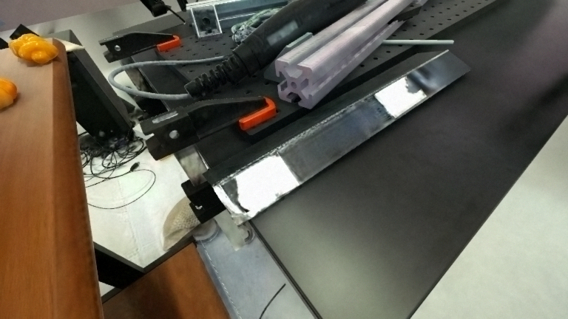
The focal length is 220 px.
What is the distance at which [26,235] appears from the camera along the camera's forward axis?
11.6 centimetres

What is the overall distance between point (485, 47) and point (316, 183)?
1.029 ft

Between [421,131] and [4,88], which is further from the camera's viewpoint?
[4,88]

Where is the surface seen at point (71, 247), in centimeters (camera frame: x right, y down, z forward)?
(-11.2, 4.6, 11.5)

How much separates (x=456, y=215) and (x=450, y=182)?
0.085ft

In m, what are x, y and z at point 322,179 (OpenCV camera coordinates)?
(0.029, 0.015, 0.164)

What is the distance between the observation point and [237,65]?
0.229 meters

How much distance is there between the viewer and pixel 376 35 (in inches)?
11.01

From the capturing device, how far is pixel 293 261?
0.414ft

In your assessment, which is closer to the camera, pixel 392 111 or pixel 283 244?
pixel 283 244

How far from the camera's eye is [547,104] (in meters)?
0.199

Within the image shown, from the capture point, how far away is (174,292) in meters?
0.728

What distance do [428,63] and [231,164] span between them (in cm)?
23.1

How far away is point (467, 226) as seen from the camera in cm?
13.1

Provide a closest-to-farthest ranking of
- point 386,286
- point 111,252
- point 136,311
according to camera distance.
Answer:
point 386,286, point 111,252, point 136,311

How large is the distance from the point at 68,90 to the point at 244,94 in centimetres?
21.1

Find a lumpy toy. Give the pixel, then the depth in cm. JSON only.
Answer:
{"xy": [21, 46], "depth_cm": 27.7}

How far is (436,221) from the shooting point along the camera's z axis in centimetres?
13.5

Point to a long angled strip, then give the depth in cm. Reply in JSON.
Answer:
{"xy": [236, 184], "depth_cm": 15.2}
